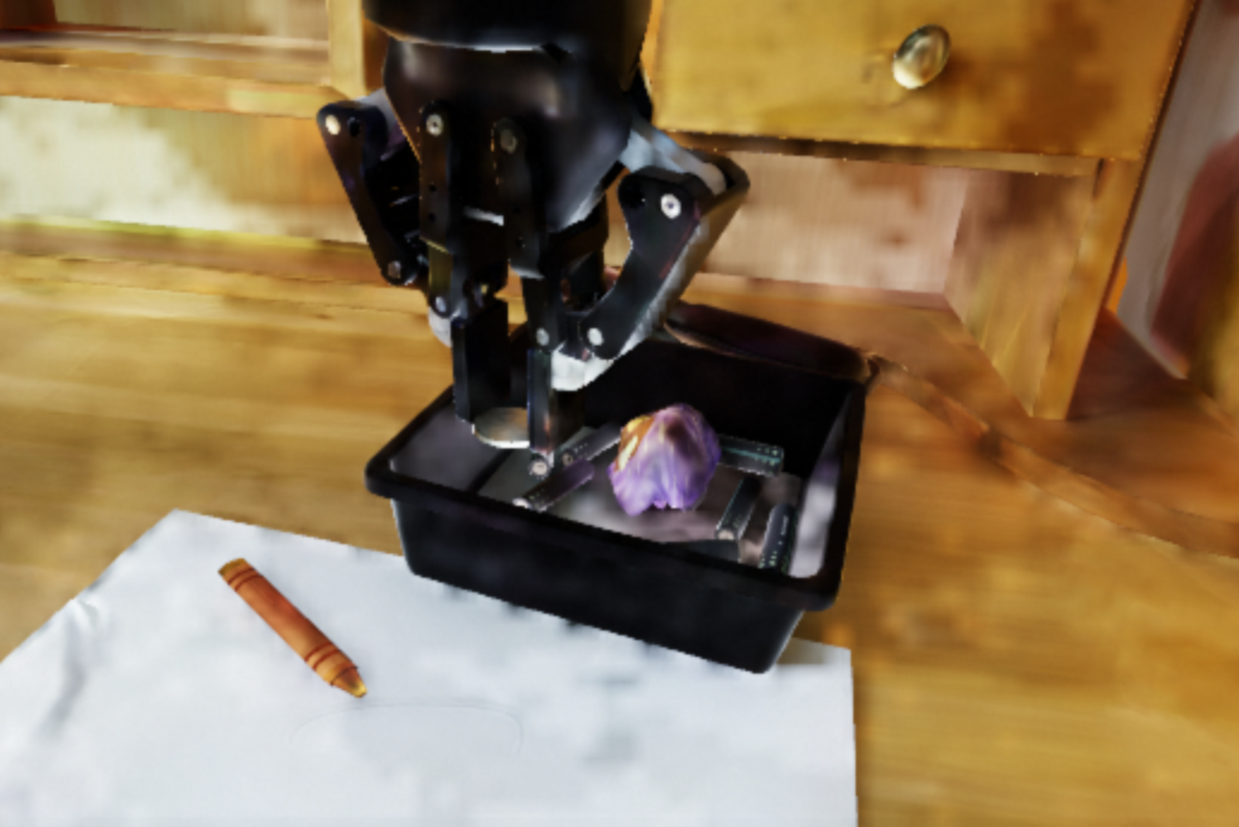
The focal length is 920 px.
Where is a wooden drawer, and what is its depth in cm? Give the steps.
Pixel: (871, 5)
Edges: (656, 33), (1173, 60)
Size in the image = √((1173 - 656)² + (60 - 33)²) = 518 px
Real size ≈ 20.9 cm
Distance = focal length × real size / size in the image = 920 × 20.9 / 518 = 37.1 cm
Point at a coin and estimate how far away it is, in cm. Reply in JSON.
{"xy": [514, 427], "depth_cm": 29.8}
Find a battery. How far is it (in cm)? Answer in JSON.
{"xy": [533, 497], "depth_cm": 39.1}
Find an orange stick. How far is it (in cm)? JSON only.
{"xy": [295, 629], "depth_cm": 32.3}
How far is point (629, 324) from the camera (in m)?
0.24
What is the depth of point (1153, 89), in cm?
37.6
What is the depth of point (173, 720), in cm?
29.1
